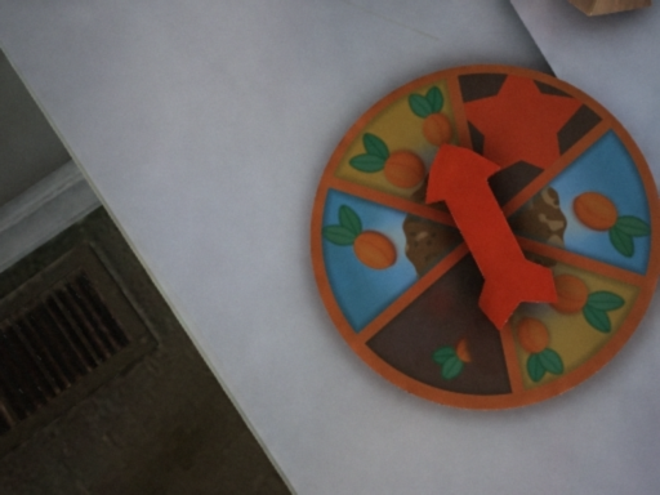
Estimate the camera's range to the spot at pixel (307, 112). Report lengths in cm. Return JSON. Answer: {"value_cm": 42.3}
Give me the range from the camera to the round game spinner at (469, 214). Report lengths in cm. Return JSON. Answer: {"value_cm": 40.3}
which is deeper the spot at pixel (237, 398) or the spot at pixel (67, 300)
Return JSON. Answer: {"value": "spot at pixel (67, 300)"}
